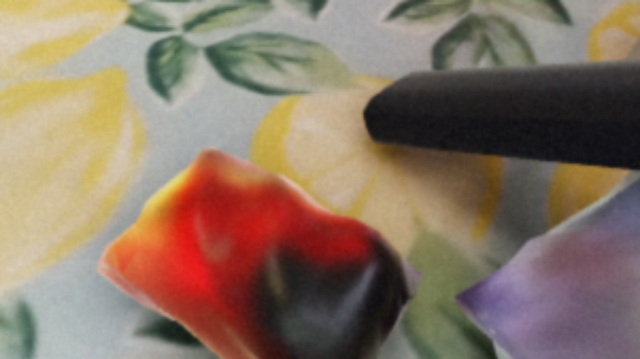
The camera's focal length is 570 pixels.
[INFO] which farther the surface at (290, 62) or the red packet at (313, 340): surface at (290, 62)
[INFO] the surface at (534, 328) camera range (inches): 4.2
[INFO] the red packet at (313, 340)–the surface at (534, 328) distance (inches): 1.5
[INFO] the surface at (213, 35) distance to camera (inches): 7.8
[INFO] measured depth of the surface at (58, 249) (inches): 5.7
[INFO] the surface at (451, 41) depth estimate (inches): 8.0
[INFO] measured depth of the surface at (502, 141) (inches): 5.1
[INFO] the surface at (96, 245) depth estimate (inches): 5.8
